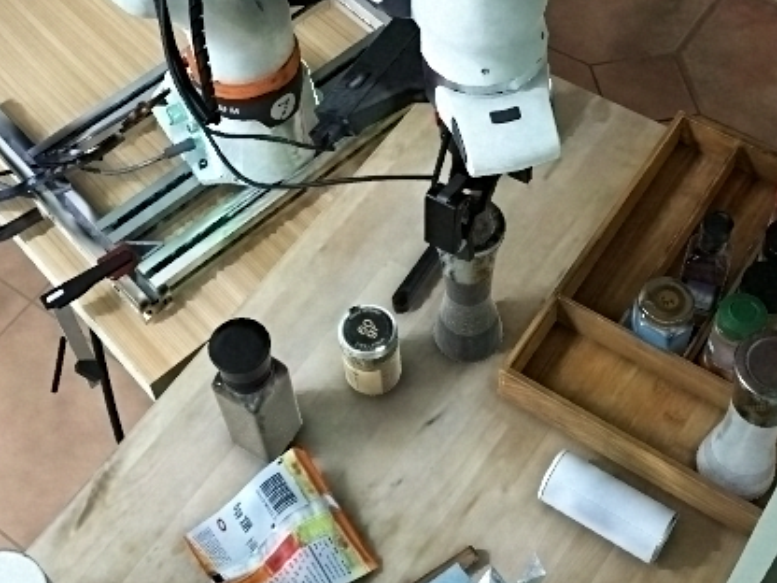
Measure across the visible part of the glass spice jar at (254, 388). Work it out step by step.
True size ≈ 6.9 cm
Edges: (217, 403), (289, 376)
Size in pixels = √((289 − 217)² + (403 − 376)²) = 77 px
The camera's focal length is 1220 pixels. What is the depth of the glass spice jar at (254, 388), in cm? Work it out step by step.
Depth = focal length × true size ÷ size in pixels = 1220 × 6.9 ÷ 77 = 109.3 cm
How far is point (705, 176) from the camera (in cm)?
127.0
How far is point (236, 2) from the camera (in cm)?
119.6
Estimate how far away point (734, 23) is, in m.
2.611
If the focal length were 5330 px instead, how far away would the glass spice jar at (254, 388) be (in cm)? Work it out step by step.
Depth = focal length × true size ÷ size in pixels = 5330 × 6.9 ÷ 77 = 477.6 cm
